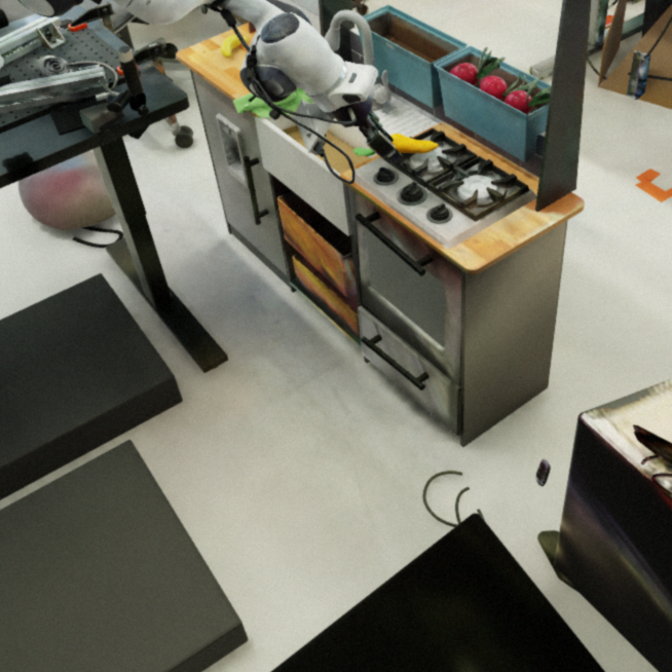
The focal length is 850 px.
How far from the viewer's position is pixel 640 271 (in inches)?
88.84

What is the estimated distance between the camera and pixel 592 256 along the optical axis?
2.32 m

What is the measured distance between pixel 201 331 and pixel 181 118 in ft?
3.71

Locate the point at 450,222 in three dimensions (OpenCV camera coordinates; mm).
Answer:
(211, -209, 1555)

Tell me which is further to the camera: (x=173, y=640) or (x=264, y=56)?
(x=173, y=640)

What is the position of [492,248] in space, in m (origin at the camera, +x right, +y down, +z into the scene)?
(0.281, -0.158, 1.518)

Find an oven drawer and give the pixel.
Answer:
[386,351]

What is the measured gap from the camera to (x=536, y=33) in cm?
320.6

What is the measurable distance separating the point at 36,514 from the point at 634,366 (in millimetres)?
1397

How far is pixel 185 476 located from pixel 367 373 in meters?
0.50

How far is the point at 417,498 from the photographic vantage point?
184.5 centimetres

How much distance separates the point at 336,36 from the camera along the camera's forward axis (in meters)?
1.80

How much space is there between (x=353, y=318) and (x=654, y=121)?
1.35m

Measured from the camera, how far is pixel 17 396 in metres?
2.03

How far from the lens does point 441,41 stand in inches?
68.87

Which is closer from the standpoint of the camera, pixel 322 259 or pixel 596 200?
pixel 322 259

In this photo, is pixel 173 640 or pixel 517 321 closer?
pixel 173 640

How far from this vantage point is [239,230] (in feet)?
8.01
